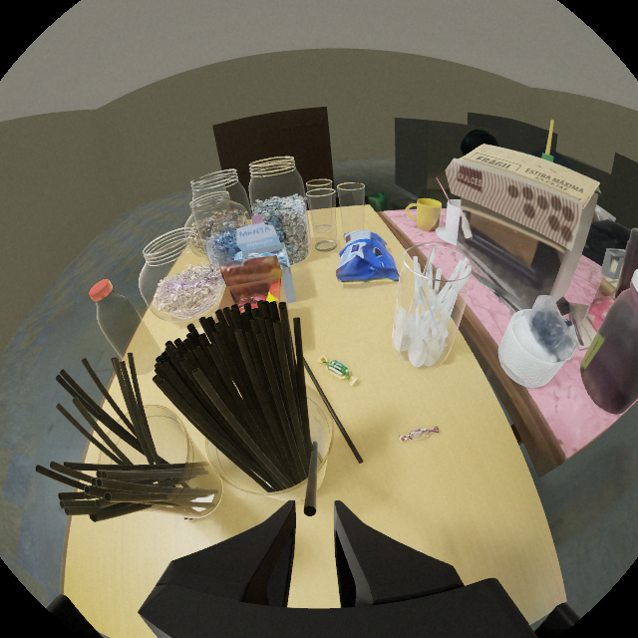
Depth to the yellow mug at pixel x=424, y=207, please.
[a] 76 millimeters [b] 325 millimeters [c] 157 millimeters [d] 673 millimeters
d
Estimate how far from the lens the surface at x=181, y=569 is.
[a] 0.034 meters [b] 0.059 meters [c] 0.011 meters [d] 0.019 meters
a
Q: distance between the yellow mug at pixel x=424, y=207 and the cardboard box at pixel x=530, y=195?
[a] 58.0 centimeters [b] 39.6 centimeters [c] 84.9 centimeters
b
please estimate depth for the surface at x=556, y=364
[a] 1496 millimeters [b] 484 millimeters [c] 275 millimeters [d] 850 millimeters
c
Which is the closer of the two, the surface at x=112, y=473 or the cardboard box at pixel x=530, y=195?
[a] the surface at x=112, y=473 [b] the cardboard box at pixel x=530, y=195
a
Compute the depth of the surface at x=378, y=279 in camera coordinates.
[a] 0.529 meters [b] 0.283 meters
a
